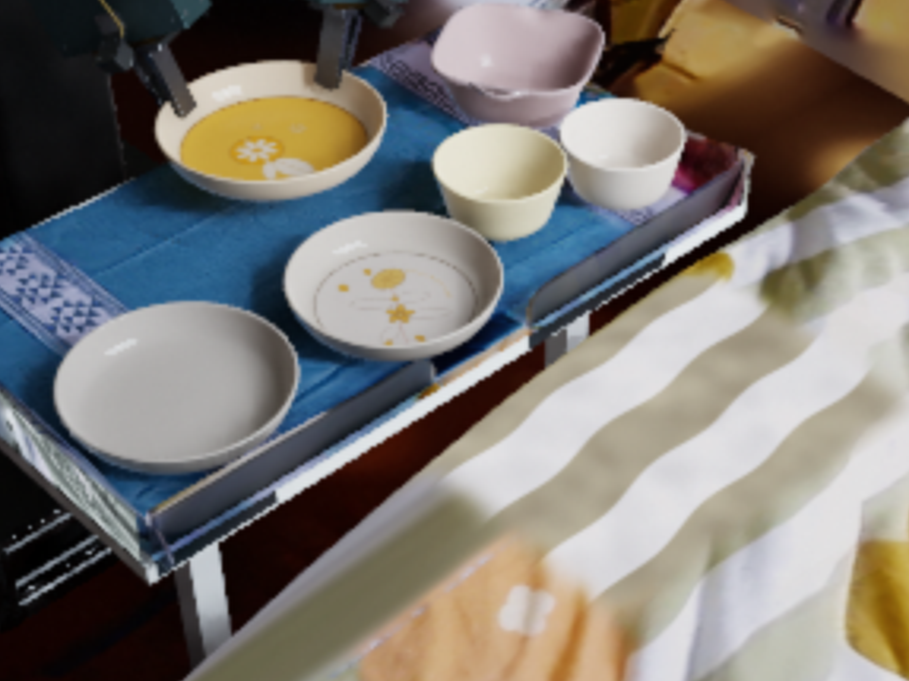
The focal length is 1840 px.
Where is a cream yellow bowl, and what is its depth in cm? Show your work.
Pixel: (483, 178)
Endpoints: (437, 182), (563, 182)
Size in pixels = 563 - 437 = 126 px
True size ≈ 11.1 cm
Depth = focal length · true size / size in pixels = 1840 · 11.1 / 126 = 162.1 cm
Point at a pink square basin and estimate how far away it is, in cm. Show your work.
Pixel: (511, 55)
Endpoints: (431, 53), (588, 76)
Size in pixels = √((588 - 431)² + (76 - 53)²) = 159 px
True size ≈ 15.9 cm
Depth = focal length · true size / size in pixels = 1840 · 15.9 / 159 = 184.0 cm
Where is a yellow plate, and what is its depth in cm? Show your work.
Pixel: (264, 134)
Endpoints: (155, 131), (382, 131)
Size in pixels = 382 - 155 = 227 px
True size ≈ 20.1 cm
Depth = focal length · true size / size in pixels = 1840 · 20.1 / 227 = 162.9 cm
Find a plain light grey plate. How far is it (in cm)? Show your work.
Pixel: (216, 410)
Endpoints: (53, 388), (297, 388)
Size in pixels = 297 - 53 = 244 px
True size ≈ 18.7 cm
Depth = focal length · true size / size in pixels = 1840 · 18.7 / 244 = 141.0 cm
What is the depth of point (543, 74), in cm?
181.8
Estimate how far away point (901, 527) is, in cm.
161.7
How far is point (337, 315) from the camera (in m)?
1.536
